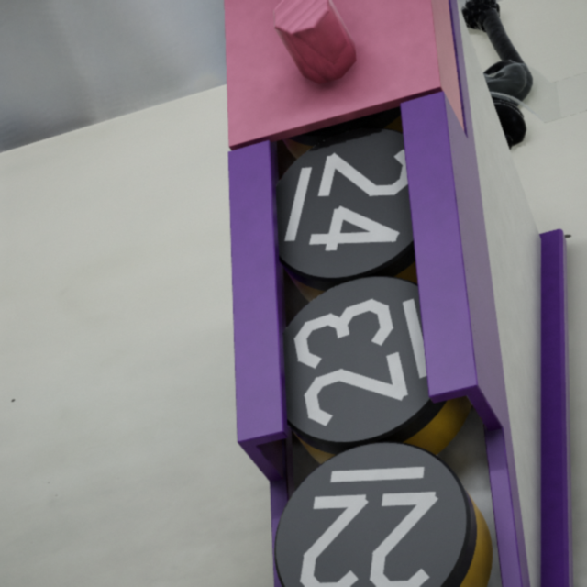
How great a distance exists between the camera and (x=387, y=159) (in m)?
0.531

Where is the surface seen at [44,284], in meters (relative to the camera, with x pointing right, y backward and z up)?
(-0.095, -0.749, 0.003)

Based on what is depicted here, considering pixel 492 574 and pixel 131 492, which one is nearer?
pixel 492 574

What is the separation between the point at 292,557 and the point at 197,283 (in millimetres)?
241

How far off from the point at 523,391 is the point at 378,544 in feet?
0.276

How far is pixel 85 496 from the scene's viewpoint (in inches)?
24.12

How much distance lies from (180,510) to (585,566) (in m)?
0.139

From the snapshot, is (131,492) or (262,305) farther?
(131,492)

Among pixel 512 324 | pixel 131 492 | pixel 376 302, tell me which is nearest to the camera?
pixel 376 302

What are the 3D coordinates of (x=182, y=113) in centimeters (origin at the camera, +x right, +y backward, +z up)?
(-4.7, -84.0, 7.7)

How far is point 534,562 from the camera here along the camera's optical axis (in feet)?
1.605

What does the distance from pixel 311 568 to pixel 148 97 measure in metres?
0.423

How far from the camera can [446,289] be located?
49.2cm

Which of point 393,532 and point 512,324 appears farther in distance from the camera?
point 512,324

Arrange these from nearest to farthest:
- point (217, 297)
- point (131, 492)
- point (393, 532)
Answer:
point (393, 532) < point (131, 492) < point (217, 297)

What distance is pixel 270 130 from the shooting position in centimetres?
54.2

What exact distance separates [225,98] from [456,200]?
1.127 ft

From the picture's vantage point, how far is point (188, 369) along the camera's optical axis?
2.153 feet

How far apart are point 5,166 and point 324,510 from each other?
0.419 metres

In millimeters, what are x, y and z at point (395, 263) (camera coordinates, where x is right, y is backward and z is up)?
(27, -514, 8)

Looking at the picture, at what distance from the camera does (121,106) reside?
34.00 inches

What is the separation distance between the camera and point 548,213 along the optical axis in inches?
25.87

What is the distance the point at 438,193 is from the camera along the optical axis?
20.06 inches
